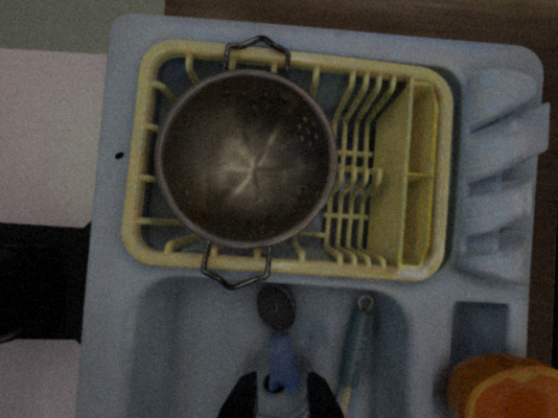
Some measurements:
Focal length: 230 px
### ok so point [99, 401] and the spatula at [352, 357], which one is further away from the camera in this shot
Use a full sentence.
Seen from the camera, of point [99, 401] and the spatula at [352, 357] the further one is the spatula at [352, 357].

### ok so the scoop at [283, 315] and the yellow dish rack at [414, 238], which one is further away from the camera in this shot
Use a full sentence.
Seen from the camera, of the scoop at [283, 315] and the yellow dish rack at [414, 238] the further one is the scoop.

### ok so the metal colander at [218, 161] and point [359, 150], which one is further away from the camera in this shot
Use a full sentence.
Seen from the camera, of the metal colander at [218, 161] and point [359, 150] the further one is point [359, 150].

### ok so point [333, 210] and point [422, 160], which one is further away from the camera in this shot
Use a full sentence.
Seen from the camera, of point [333, 210] and point [422, 160] the further one is point [333, 210].

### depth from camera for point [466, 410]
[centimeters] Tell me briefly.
Point [466, 410] lies at roughly 10.7 cm from the camera.

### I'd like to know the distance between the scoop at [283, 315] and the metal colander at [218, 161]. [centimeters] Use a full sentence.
The segment joining the scoop at [283, 315] and the metal colander at [218, 161] has a length of 13.0 cm.

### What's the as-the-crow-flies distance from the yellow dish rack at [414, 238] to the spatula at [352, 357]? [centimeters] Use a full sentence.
The distance separating the yellow dish rack at [414, 238] and the spatula at [352, 357] is roughly 10.6 cm.

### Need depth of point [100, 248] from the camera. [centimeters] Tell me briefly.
The range from the camera to point [100, 248] is 14.3 cm.

